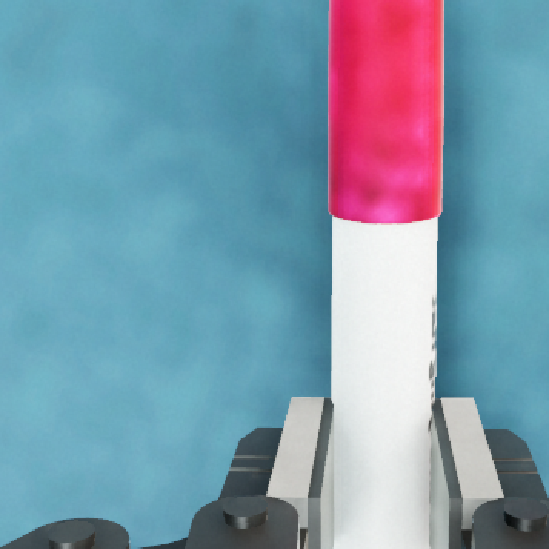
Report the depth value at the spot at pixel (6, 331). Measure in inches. Estimated at 7.2 in.
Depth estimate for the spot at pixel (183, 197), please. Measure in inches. Roughly 6.9 in.
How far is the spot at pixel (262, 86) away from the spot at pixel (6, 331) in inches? Close to 2.4 in.
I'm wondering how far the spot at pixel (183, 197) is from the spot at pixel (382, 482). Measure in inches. Close to 2.3 in.
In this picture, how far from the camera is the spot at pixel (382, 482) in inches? Roughly 5.9 in from the viewpoint.
